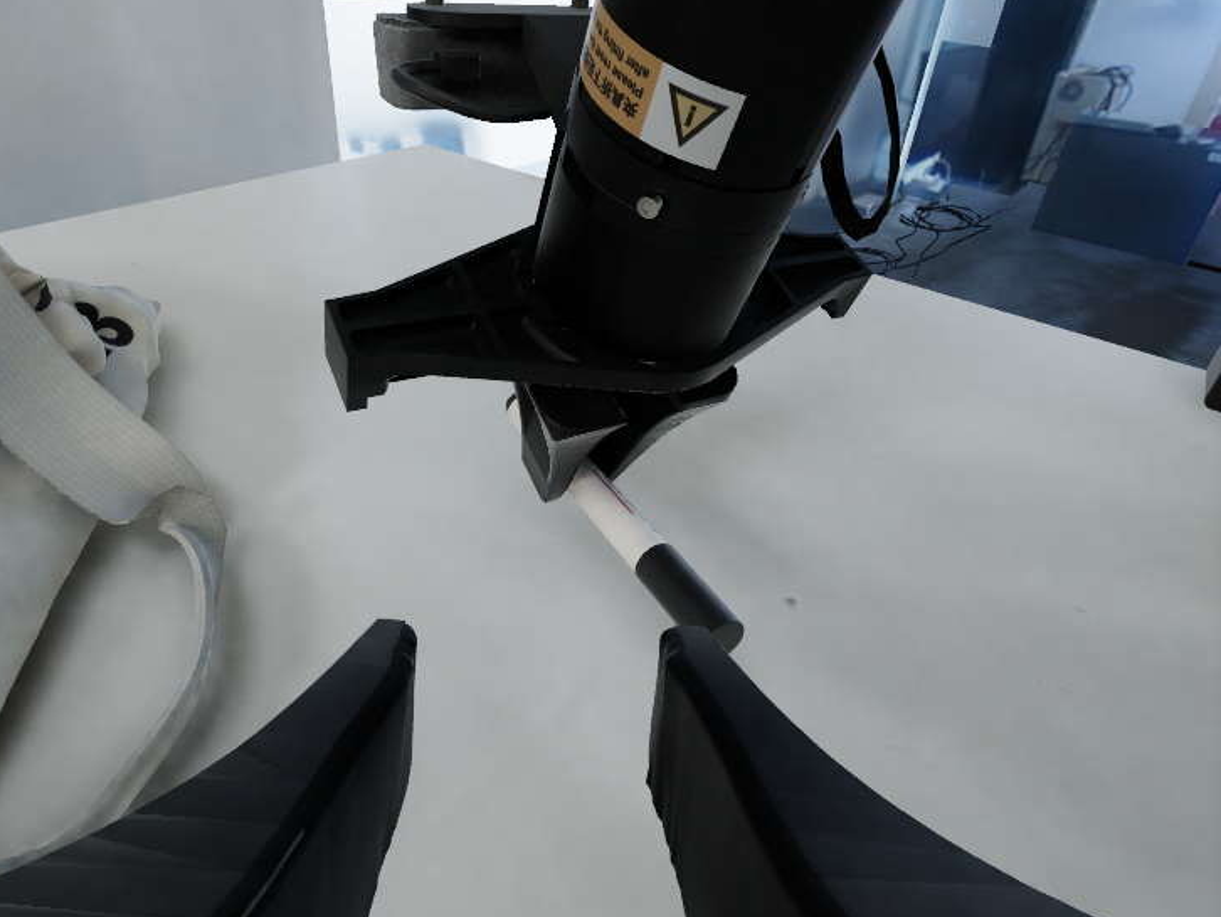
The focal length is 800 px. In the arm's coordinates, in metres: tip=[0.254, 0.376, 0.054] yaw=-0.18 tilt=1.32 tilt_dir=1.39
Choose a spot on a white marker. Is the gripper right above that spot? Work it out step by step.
White marker: at (602, 495)
Where the gripper would land: below the picture
Gap right in the picture: about 0.019 m
Gap up in the picture: about 0.126 m
Picture right, in the arm's axes = (cos(yaw), sin(yaw)) = (cos(-0.18), sin(-0.18)) = (0.984, -0.179)
Picture up, in the arm's axes = (-sin(yaw), cos(yaw)) = (0.179, 0.984)
Move = gap right * picture right + gap up * picture up = 0.019 * (0.984, -0.179) + 0.126 * (0.179, 0.984) = (0.041, 0.121) m
Goal = tip + move = (0.254, 0.376) + (0.041, 0.121) = (0.295, 0.497) m
Distance to move = sqrt(0.041^2 + 0.121^2) = 0.128 m
Lined up (within 0.02 m)? 0.128 >= 0.02, so no
